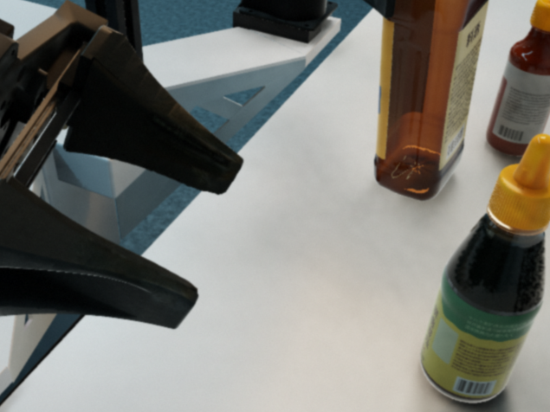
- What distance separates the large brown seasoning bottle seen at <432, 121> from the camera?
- about 49.9 centimeters
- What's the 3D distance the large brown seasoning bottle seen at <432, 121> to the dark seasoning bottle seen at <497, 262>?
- about 18.0 centimeters
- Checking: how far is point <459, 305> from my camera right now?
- about 36.6 centimeters
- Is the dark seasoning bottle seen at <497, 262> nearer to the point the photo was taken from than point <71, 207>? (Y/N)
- Y
